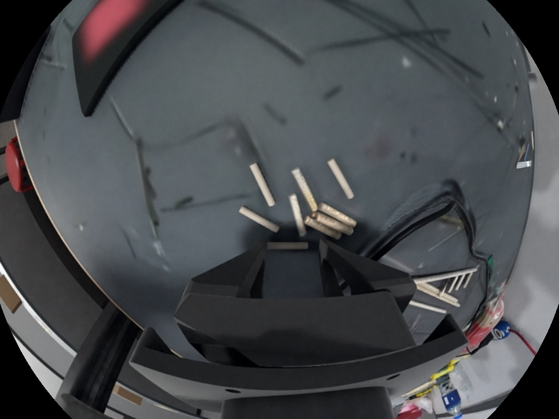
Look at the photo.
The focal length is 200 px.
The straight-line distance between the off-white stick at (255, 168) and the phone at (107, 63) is 131 mm.
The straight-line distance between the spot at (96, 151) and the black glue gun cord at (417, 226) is 239 mm.
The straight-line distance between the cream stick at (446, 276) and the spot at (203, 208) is 236 mm.
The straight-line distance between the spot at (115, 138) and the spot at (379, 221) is 201 mm.
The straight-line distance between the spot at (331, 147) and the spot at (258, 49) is 72 mm.
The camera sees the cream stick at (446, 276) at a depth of 154 mm.
